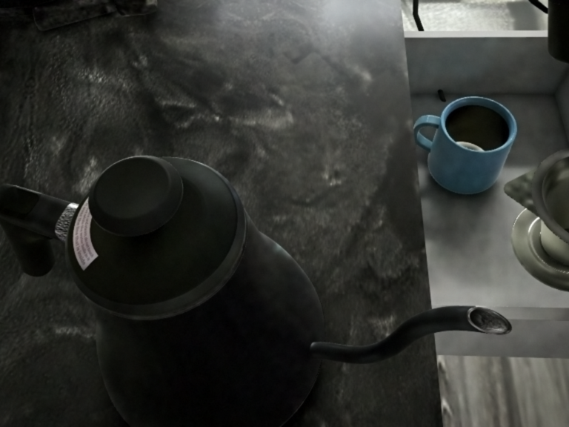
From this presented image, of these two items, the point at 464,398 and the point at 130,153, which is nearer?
the point at 130,153

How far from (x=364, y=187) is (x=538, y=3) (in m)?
0.222

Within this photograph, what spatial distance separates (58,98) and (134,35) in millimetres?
105

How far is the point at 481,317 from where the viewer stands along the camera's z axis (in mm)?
229

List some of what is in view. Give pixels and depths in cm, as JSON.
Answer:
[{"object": "black round lid", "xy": [137, 266], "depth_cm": 22.0}, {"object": "coffee dripper", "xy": [556, 210], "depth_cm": 47.3}, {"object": "blue mug", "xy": [452, 161], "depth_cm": 57.3}, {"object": "black kettle", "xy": [255, 343], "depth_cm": 27.3}]

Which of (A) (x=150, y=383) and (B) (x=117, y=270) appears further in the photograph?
(A) (x=150, y=383)

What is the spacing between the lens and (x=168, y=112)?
1.616 feet

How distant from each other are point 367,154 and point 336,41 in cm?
14.5

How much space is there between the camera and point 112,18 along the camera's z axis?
569mm

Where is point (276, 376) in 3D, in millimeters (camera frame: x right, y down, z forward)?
(-4, 92, 296)

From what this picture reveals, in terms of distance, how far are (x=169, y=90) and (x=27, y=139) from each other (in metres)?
0.135

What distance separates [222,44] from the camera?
53.7 cm

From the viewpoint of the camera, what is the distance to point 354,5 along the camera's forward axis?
0.556 meters

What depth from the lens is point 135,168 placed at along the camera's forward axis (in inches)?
8.52

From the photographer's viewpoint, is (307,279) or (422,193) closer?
(307,279)

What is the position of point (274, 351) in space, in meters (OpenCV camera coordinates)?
(-0.005, 0.075, 0.288)

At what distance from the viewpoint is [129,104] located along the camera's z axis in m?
0.501

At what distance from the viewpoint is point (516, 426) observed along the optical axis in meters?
1.117
